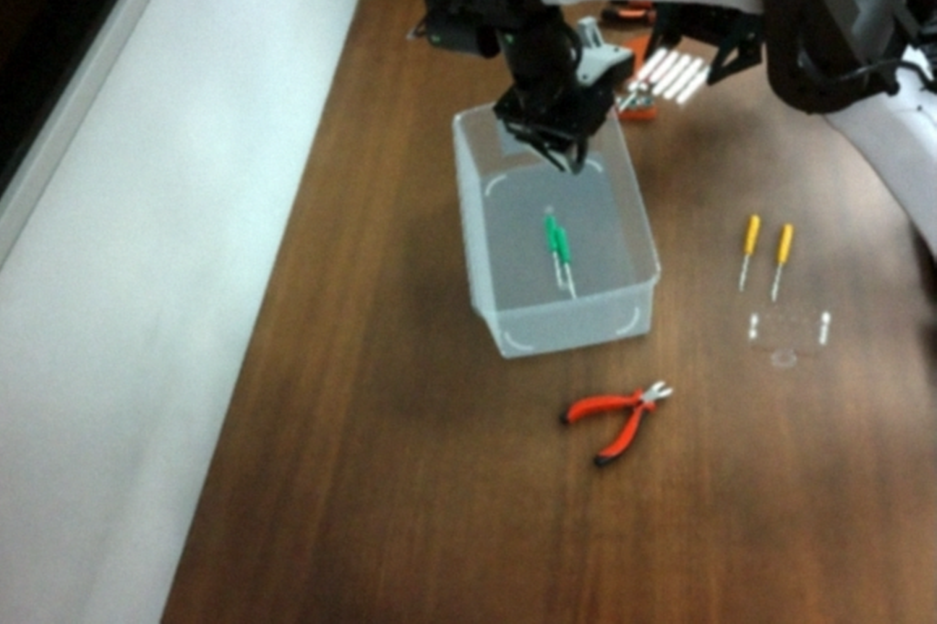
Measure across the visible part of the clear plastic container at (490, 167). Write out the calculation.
True size ≈ 18.9 cm
Edges: (463, 235), (644, 211)
Size in pixels = √((644 − 463)² + (235 − 211)²) = 183 px
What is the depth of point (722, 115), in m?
1.05
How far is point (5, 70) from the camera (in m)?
0.73
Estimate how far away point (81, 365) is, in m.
0.73
